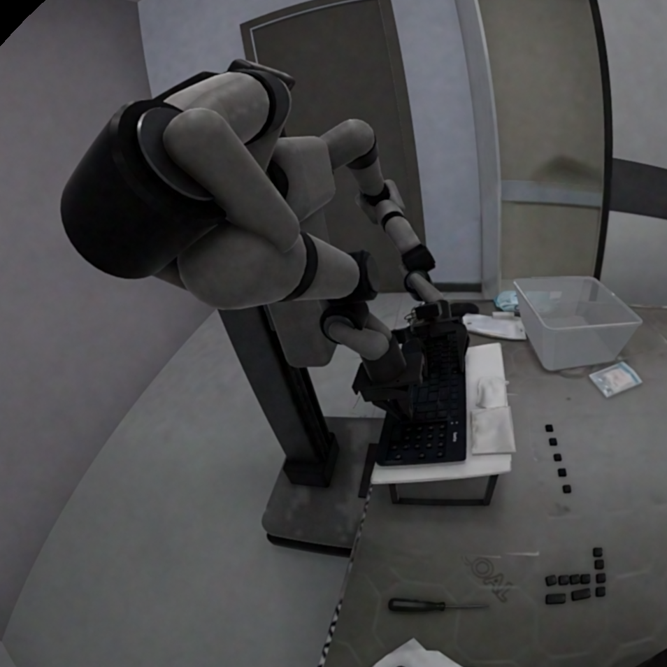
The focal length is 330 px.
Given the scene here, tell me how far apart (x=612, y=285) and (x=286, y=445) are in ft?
5.544

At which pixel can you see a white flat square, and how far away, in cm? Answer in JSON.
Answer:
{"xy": [499, 421], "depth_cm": 46.7}

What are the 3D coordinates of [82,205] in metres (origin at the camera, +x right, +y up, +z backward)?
(-0.122, 0.063, -0.119)

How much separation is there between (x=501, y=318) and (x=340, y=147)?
71.4 cm

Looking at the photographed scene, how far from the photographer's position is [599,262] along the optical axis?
1.236m

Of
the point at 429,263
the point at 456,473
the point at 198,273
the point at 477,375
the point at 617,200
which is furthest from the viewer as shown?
the point at 617,200

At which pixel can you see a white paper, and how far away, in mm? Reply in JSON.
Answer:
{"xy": [411, 658], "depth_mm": 298}

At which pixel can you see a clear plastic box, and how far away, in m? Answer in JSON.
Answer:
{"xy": [603, 321], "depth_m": 0.762}

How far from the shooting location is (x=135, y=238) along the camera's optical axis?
0.441 feet

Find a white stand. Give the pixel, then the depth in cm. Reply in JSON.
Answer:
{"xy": [489, 356], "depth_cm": 62.4}

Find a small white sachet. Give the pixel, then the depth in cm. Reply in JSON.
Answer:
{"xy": [621, 374], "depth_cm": 63.0}

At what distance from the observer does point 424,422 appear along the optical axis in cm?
52.5

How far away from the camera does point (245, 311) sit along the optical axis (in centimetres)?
63.3

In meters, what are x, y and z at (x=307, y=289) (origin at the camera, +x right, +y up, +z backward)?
(-0.021, 0.037, -0.271)

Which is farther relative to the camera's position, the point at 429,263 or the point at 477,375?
the point at 429,263

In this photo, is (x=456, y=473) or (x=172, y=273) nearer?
(x=172, y=273)

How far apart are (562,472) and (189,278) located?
67.3cm

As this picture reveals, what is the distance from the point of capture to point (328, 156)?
542mm

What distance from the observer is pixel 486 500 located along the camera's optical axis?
18.82 inches

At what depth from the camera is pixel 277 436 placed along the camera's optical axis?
84.5 cm

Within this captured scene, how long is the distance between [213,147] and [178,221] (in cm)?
3.8

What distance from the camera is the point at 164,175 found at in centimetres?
12.4
